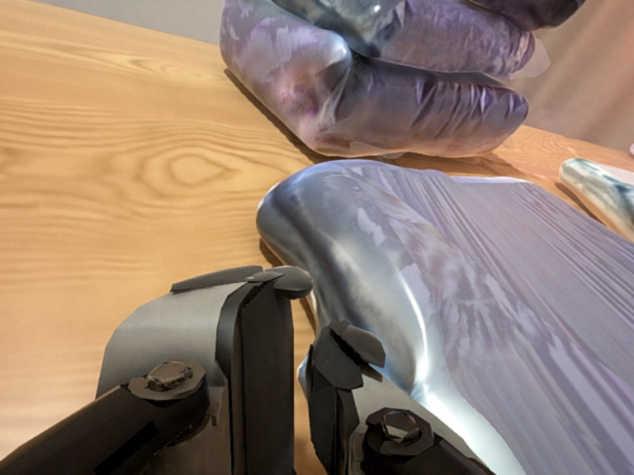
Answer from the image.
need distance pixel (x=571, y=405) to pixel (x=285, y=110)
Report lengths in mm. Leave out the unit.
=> 282
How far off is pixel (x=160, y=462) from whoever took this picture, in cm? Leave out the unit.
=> 3.9
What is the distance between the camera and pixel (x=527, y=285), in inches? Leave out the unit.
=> 6.4
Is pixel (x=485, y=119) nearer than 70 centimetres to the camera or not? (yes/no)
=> yes
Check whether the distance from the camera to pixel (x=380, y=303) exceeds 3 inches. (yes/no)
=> yes
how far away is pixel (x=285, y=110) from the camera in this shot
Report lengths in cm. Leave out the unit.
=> 30.7
